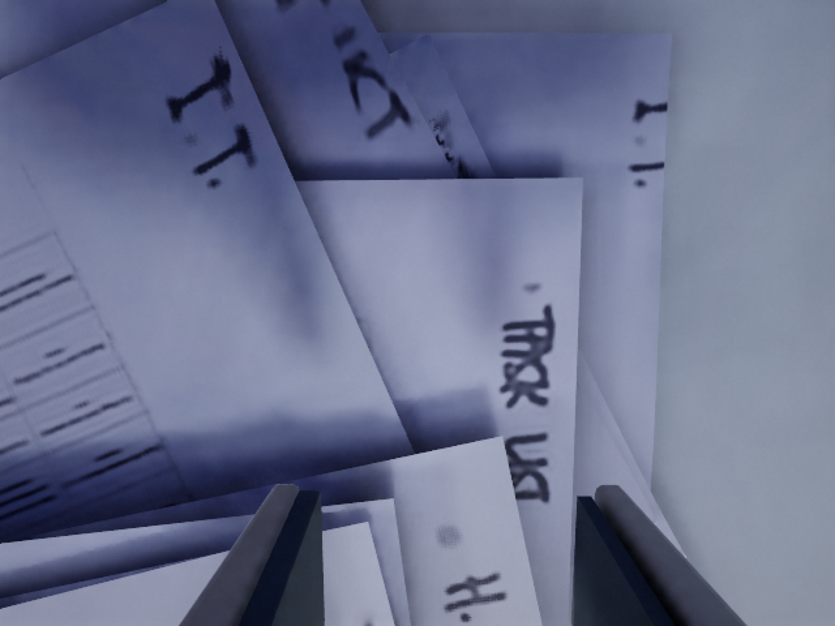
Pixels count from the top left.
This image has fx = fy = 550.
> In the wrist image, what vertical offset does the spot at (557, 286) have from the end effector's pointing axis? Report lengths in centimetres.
3 up
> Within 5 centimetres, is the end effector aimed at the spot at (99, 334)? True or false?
false
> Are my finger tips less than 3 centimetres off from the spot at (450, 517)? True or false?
false
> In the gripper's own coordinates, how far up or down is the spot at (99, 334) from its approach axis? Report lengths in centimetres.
2 up
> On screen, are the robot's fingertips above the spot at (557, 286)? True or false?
false
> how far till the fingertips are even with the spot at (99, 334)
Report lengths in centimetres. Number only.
5
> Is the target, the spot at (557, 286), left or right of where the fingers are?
right
